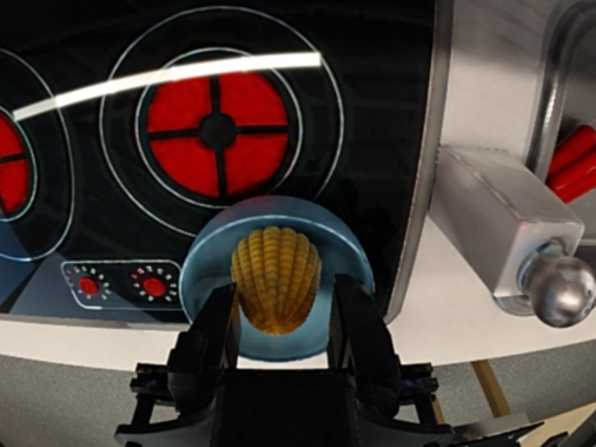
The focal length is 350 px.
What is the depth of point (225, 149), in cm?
13.3
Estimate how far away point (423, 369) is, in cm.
10.6
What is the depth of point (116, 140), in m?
0.13
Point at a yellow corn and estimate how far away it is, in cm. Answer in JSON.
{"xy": [277, 308], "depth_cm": 12.4}
